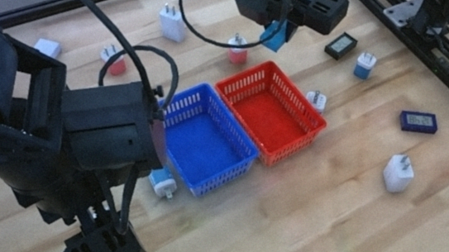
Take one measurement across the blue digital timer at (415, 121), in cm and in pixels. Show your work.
Real size ≈ 6.2 cm
Edges: (400, 120), (437, 124)
Size in pixels = √((437 - 400)² + (124 - 120)²) = 37 px
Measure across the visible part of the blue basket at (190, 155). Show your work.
Real size ≈ 11.1 cm
Edges: (170, 160), (233, 117)
Size in pixels = √((233 - 170)² + (160 - 117)²) = 76 px
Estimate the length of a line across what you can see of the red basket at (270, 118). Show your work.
Real size ≈ 15.3 cm
Edges: (246, 70), (300, 150)
Size in pixels = √((300 - 246)² + (150 - 70)²) = 97 px
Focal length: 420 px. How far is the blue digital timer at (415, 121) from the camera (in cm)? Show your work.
Distance from the camera = focal length · real size / size in pixels = 420 · 6.2 / 37 = 70.4 cm
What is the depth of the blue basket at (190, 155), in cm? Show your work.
Distance from the camera = focal length · real size / size in pixels = 420 · 11.1 / 76 = 61.3 cm
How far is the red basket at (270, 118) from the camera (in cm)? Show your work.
Distance from the camera = focal length · real size / size in pixels = 420 · 15.3 / 97 = 66.2 cm
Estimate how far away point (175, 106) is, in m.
0.64
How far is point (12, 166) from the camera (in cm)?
29.2
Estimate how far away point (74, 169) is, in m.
0.35
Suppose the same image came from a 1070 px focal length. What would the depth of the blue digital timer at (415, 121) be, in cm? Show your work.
Distance from the camera = focal length · real size / size in pixels = 1070 · 6.2 / 37 = 179.3 cm
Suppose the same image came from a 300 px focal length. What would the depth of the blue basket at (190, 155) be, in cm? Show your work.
Distance from the camera = focal length · real size / size in pixels = 300 · 11.1 / 76 = 43.8 cm
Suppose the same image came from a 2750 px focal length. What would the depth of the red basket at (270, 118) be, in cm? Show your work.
Distance from the camera = focal length · real size / size in pixels = 2750 · 15.3 / 97 = 433.8 cm
